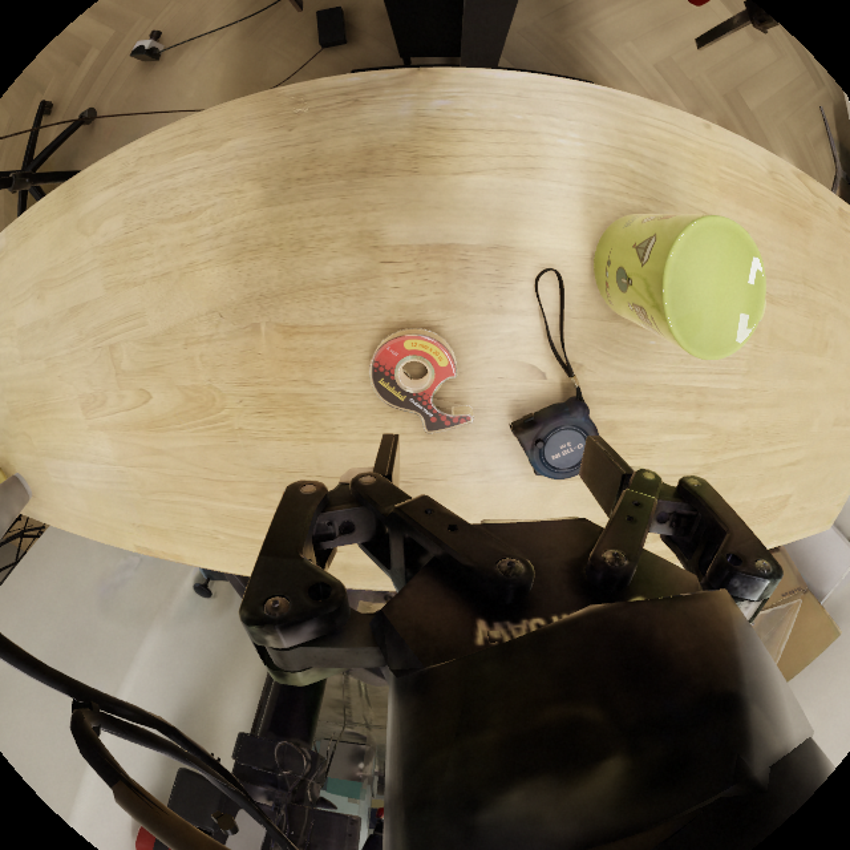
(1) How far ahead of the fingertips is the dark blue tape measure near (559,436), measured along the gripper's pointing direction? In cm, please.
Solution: It's 8.8 centimeters.
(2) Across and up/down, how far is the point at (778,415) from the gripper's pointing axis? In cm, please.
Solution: The sideways and vertical offset from the gripper's axis to the point at (778,415) is 37.1 centimeters to the right and 2.3 centimeters down.
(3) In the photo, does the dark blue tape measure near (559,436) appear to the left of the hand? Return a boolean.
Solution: False
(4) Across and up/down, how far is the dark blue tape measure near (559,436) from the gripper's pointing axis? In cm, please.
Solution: The in-plane displacement from the gripper axis to the dark blue tape measure near (559,436) amounts to 7.1 centimeters to the right and 3.6 centimeters down.
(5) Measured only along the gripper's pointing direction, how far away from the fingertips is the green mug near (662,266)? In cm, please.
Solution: That'd be 1.2 centimeters.
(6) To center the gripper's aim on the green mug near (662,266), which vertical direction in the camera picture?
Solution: Shift up, then it points at the green mug near (662,266).
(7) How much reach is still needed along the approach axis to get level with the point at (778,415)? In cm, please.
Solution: About 11.1 centimeters along the axis.
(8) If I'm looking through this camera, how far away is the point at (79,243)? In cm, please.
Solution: I'd say 22.0 centimeters.
